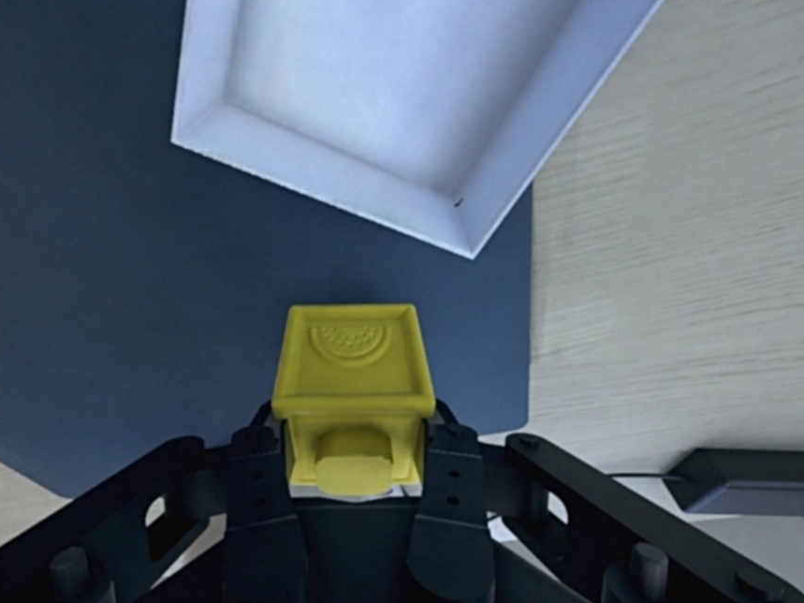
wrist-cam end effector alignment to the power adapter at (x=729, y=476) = Right 26.3 centimetres; down 9.0 centimetres.
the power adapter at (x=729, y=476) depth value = 26.6 centimetres.
